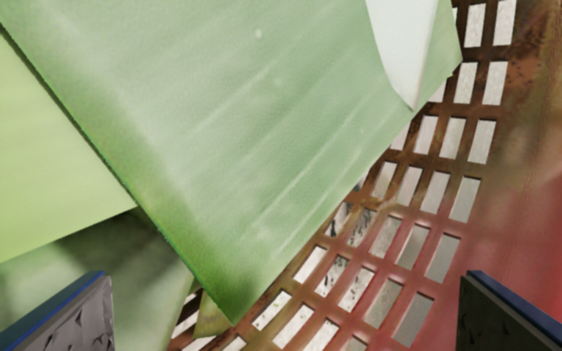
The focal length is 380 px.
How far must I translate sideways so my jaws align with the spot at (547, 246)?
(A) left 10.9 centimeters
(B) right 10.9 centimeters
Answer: (B) right 10.9 centimeters
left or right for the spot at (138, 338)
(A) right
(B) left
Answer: (B) left
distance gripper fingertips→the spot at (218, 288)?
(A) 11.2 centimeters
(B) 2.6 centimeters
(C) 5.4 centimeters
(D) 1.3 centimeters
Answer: (B) 2.6 centimeters
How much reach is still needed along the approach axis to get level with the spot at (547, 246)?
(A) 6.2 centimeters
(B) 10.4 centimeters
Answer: (A) 6.2 centimeters
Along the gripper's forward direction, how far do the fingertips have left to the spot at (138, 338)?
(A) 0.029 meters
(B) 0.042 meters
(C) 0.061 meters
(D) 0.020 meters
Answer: (B) 0.042 meters
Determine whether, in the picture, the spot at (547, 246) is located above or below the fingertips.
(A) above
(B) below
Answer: (A) above
